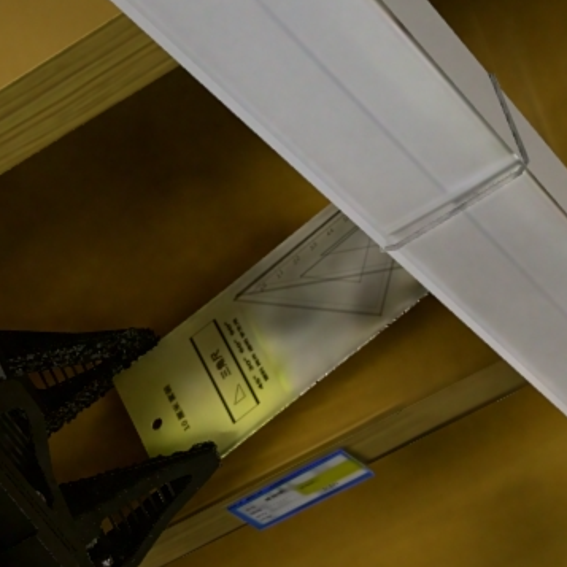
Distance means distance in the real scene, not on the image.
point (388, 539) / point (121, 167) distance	305mm
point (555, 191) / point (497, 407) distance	477mm
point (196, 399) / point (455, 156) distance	258mm
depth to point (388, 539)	1029mm
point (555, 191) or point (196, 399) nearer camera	point (555, 191)
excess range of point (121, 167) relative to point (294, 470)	145mm
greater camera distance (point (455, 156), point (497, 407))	point (497, 407)
